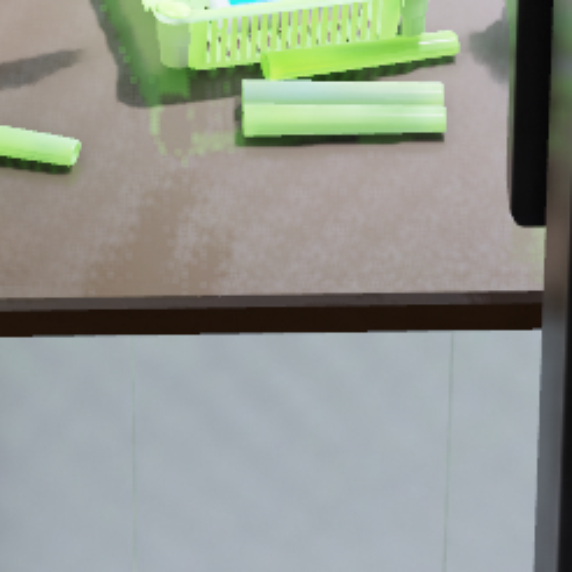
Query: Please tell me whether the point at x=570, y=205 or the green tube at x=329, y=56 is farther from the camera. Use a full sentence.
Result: Ranking the point at x=570, y=205 and the green tube at x=329, y=56 by depth, the farther comes out as the green tube at x=329, y=56.
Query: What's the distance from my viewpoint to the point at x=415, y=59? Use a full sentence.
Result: As far as I can tell, the point at x=415, y=59 is 3.17 m from the camera.
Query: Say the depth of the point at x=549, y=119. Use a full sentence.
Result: Looking through the camera, the point at x=549, y=119 is about 2.65 m away.
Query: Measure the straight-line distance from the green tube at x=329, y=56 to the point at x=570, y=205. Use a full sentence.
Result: The 3D distance between the green tube at x=329, y=56 and the point at x=570, y=205 comes to 0.67 m.
